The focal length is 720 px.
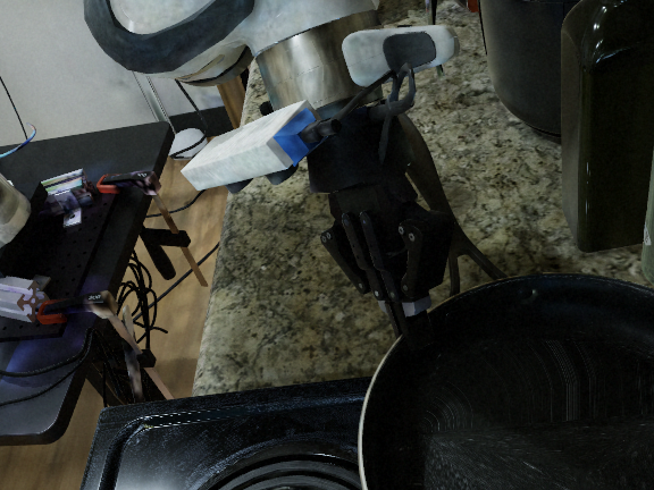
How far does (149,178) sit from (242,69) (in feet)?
1.728

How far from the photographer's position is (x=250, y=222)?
82.7 centimetres

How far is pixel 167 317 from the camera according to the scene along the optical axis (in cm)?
204.2

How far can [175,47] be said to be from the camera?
442 millimetres

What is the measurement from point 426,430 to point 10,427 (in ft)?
1.859

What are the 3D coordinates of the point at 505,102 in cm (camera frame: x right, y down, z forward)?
(20.2, -16.1, 81.9)

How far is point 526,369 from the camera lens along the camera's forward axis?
1.729ft

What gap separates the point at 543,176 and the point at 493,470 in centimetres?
38.6

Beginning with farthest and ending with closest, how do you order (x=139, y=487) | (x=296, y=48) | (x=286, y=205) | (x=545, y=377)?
(x=286, y=205) → (x=139, y=487) → (x=545, y=377) → (x=296, y=48)

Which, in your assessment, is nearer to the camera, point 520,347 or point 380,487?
point 380,487

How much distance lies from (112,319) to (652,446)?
680 millimetres

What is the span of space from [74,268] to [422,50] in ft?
2.344

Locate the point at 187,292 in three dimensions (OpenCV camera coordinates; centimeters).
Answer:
(-40.6, 13.7, 209.1)

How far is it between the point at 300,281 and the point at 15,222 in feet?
1.529

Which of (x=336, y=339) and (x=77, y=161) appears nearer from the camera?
(x=336, y=339)

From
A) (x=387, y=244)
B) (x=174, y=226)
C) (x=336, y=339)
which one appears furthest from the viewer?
(x=174, y=226)

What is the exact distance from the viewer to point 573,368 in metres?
0.523

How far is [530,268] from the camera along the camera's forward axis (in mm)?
689

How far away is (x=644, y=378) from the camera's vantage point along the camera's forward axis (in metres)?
0.510

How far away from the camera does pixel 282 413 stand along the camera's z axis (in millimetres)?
579

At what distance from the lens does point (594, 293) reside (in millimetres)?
531

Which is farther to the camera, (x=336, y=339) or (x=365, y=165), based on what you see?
(x=336, y=339)

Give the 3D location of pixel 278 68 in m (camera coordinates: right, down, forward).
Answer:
(-0.031, -0.112, 0.456)
